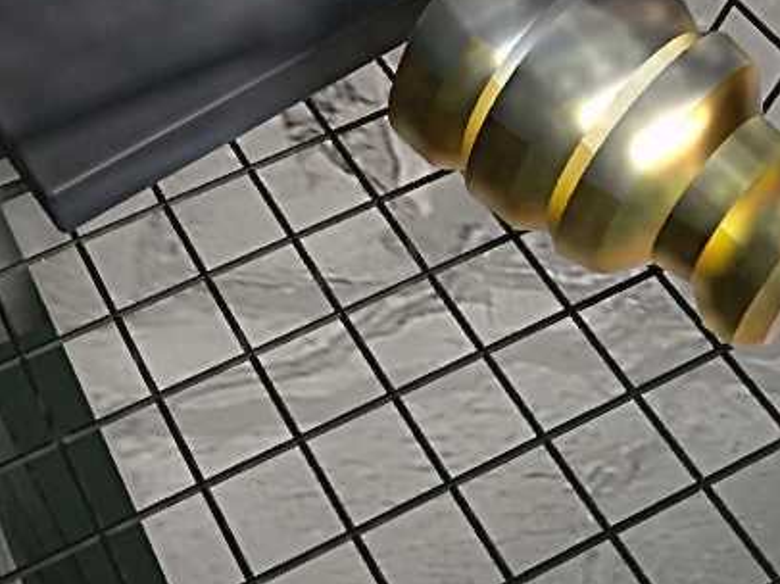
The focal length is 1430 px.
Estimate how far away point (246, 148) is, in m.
0.530
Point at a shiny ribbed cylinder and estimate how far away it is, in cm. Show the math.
Pixel: (586, 135)
Opposite edges: (551, 241), (712, 31)
Apparent span = sqrt((712 - 551)**2 + (241 - 31)**2) = 265 px
True span ~ 2.7 cm
Depth = focal length * true span / apparent span = 1430 * 2.7 / 265 = 14.6 cm
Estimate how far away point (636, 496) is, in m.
0.432
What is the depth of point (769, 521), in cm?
42.4
